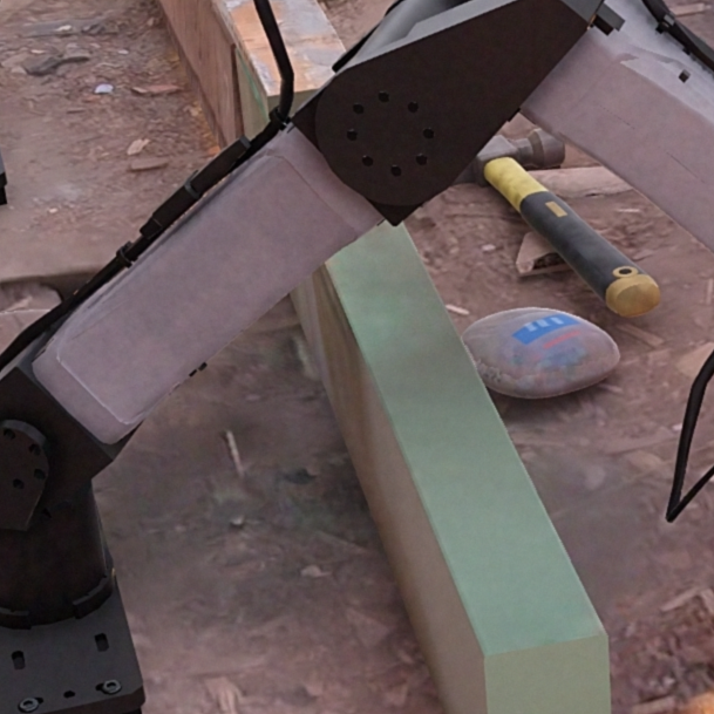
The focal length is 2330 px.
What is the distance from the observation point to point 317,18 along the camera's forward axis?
1.548 metres

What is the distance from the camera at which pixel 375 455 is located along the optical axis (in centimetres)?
118.2

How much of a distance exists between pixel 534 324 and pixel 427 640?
0.283 meters

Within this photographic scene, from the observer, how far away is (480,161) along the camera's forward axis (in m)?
1.543

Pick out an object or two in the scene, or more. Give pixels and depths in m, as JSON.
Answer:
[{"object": "long green beam", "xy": [536, 667], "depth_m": 0.948}]

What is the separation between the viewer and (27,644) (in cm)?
112.2

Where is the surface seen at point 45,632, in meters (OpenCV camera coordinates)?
(-0.151, 0.133, 1.129)

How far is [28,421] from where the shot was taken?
1.066m

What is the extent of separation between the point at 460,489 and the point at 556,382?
0.262 meters

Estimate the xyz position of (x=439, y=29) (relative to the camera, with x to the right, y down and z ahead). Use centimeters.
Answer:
(3.1, -12.6, 89.4)

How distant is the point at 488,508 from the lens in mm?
1037

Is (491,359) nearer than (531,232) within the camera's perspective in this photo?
Yes

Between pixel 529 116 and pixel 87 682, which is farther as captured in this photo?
pixel 87 682

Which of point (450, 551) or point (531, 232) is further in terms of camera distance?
point (531, 232)

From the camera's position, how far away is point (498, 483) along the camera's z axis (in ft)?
3.458

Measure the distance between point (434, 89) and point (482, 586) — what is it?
0.216 meters

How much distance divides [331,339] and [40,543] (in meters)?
0.246

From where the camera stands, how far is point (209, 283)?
3.313 feet
